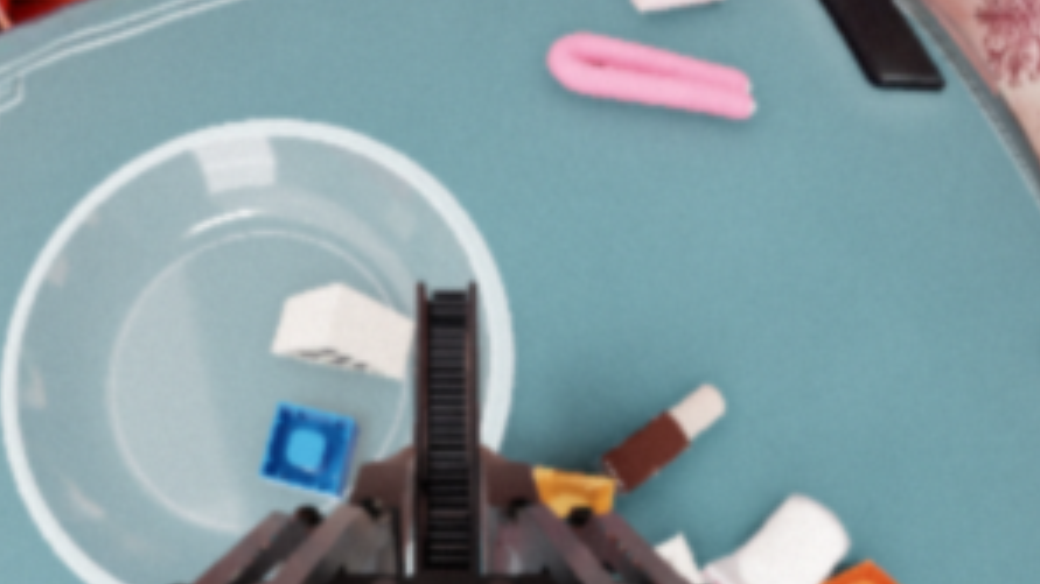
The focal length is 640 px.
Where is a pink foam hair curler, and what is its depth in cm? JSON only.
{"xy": [688, 85], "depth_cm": 33.4}
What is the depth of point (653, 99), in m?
0.339
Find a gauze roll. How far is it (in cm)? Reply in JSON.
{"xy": [814, 540], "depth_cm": 21.6}
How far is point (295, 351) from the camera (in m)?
0.272
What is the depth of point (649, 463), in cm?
24.7
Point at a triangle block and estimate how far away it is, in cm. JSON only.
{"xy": [358, 344], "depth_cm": 26.5}
